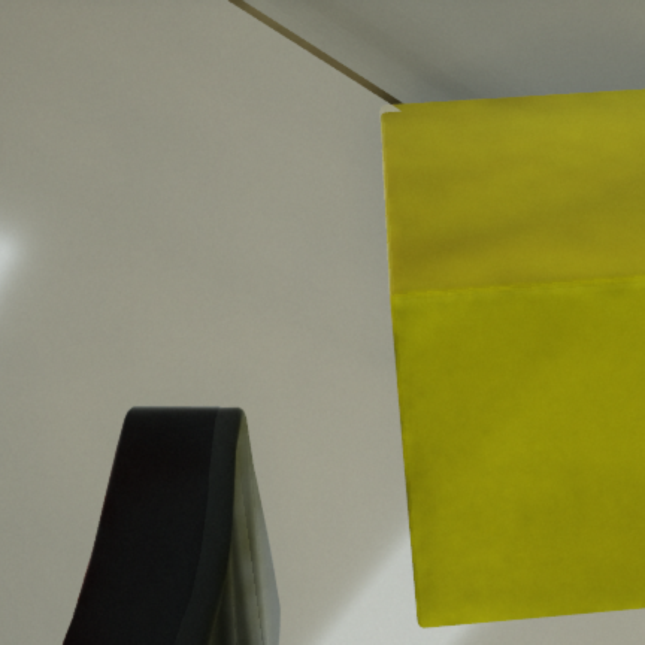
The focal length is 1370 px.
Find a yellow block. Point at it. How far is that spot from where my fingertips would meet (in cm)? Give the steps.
Where the fingertips would meet: at (589, 508), depth ≈ 9.0 cm
Yellow block: at (606, 393), depth ≈ 7.8 cm
Ahead = object depth − fingertip depth = 7.8 − 9.0 = -1.2 cm
Right of the fingertips ≈ 0.0 cm
Down from the fingertips ≈ -0.8 cm
Total distance = √(ahead² + right² + down²) = √((-1.2)² + 0.0² + (-0.8)²) = 1.4 cm
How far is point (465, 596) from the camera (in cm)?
8.6
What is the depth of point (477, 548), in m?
0.08
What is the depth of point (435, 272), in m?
0.07
